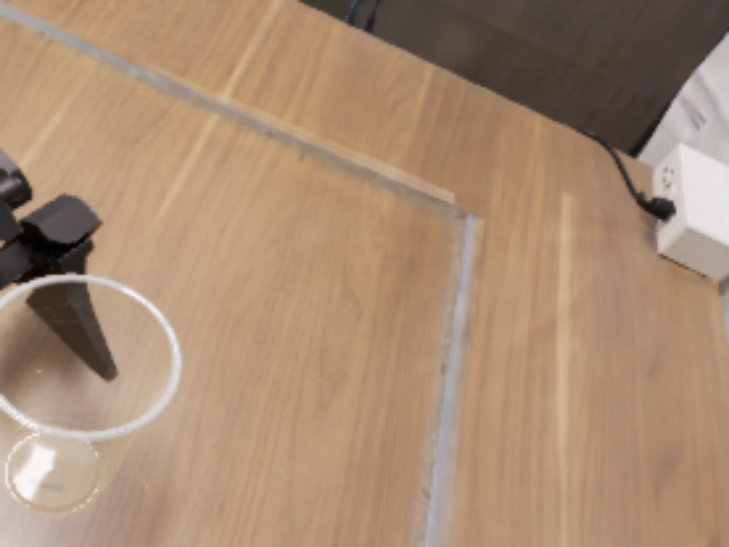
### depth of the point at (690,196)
Roughly 86.7 centimeters

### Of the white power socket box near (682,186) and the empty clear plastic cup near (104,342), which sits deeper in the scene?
The white power socket box

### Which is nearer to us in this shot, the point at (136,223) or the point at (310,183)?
The point at (136,223)

